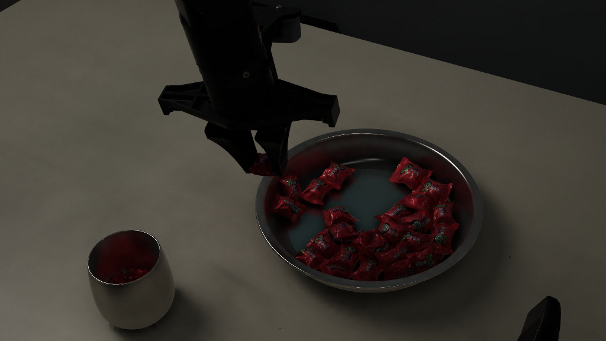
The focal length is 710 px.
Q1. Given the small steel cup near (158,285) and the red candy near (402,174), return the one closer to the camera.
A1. The small steel cup.

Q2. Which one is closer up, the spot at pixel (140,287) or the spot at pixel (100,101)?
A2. The spot at pixel (140,287).

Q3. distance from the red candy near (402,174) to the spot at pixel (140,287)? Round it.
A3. 13 inches.

